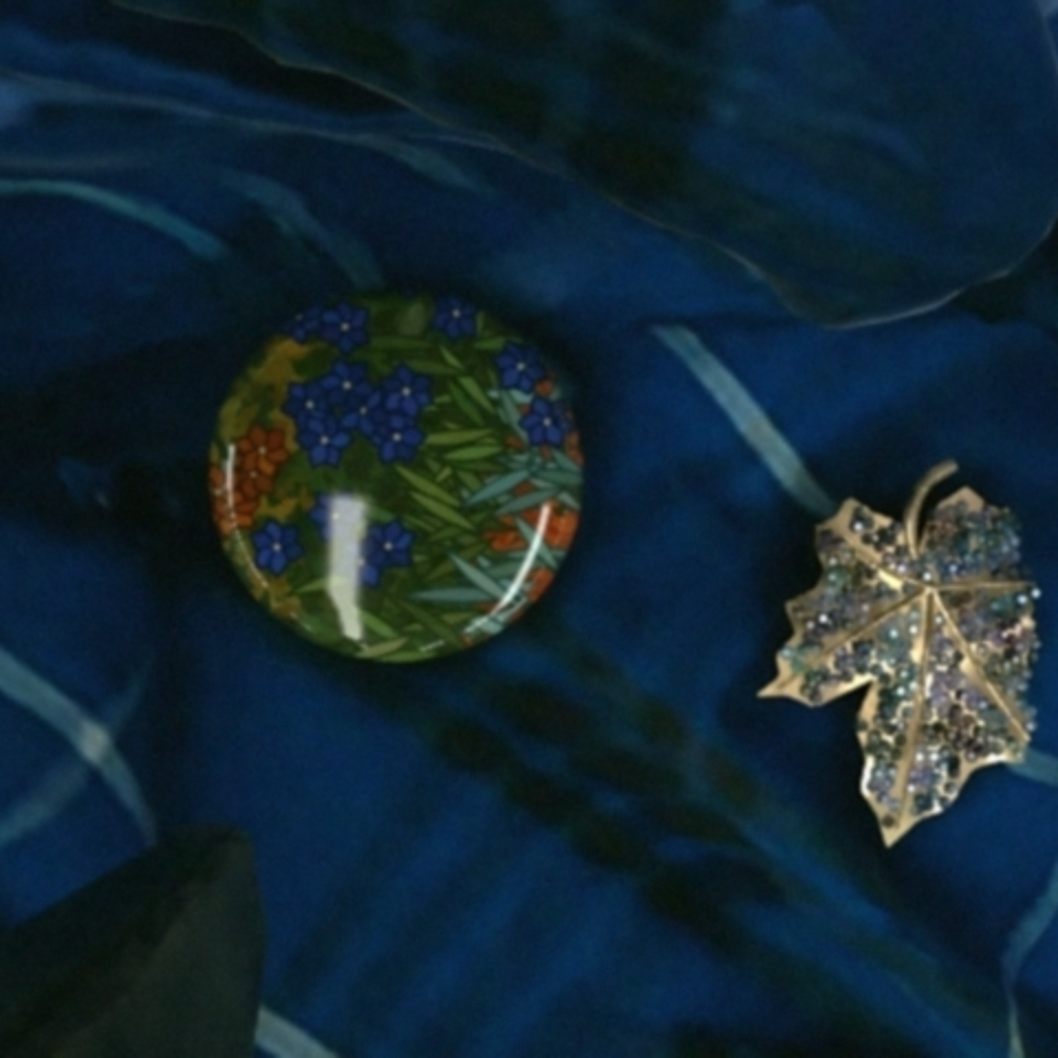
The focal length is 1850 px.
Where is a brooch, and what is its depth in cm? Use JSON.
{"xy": [926, 706], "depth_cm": 22.1}
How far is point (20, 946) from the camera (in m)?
0.09
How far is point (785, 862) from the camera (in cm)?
21.9
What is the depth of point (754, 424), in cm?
23.0
